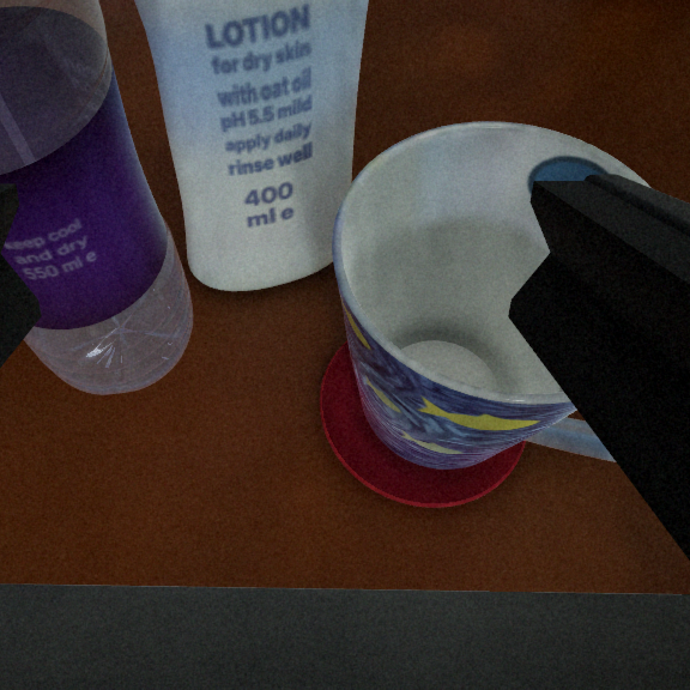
remaining gripper advance to point (64, 240) (centimeters) = 5.5
closest to claw, point (386, 365) or point (246, 229) = point (386, 365)
planar gripper move to point (64, 240) (centimeters; count right and up as positive) = (-5.6, -2.1)
